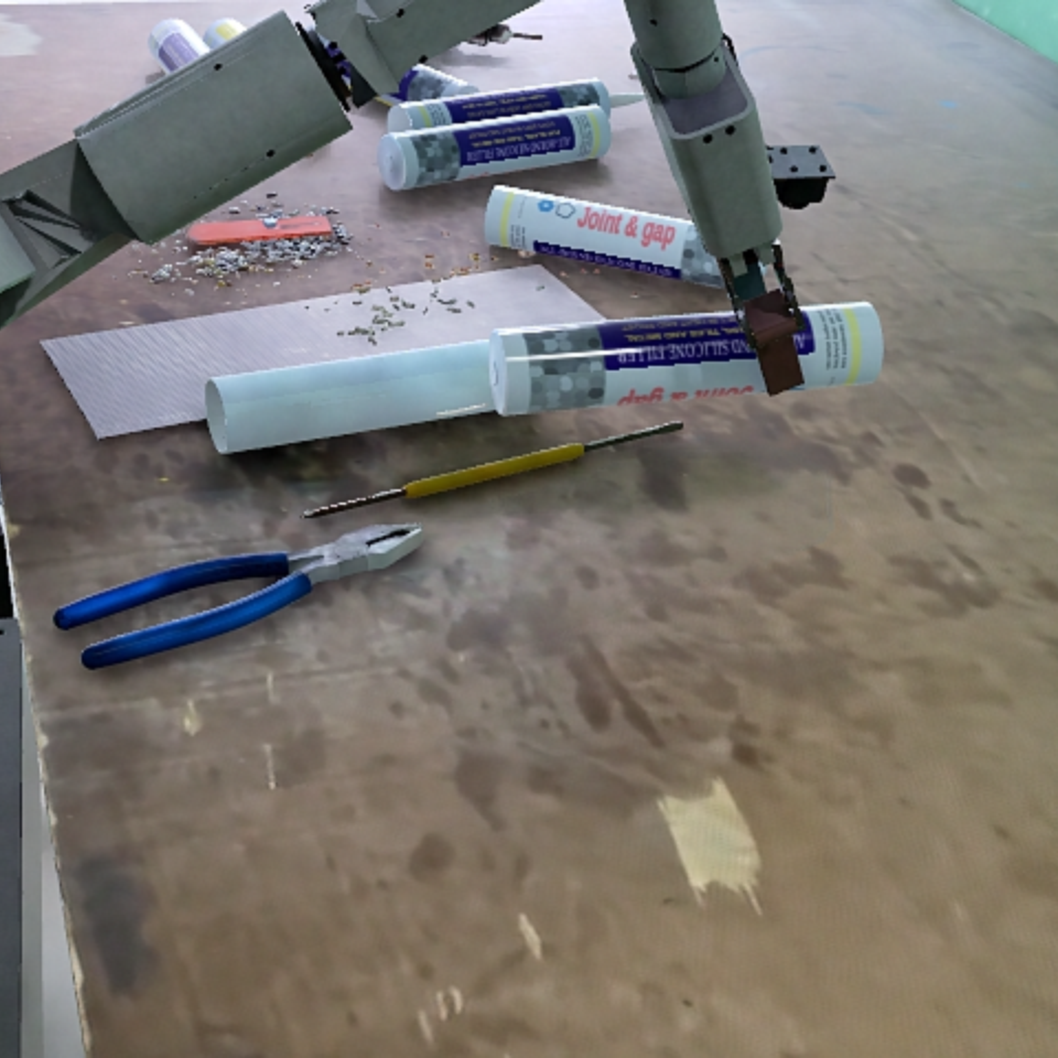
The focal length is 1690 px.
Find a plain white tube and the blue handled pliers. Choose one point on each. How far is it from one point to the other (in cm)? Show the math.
Plain white tube: at (267, 406), depth ≈ 103.5 cm
Blue handled pliers: at (100, 605), depth ≈ 88.9 cm
Gap in the image plane ≈ 12.8 cm
Depth gap = 103.5 - 88.9 = 14.6 cm
Distance = √(gap in the image plane² + depth gap²) = √(12.8² + 14.6²) = 19.4 cm
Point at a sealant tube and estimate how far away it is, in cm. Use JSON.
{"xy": [560, 232], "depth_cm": 133.1}
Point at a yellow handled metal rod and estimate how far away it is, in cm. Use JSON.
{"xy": [479, 477], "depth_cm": 104.9}
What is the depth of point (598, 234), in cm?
132.6
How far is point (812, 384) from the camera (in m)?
0.955
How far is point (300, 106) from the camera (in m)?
0.654
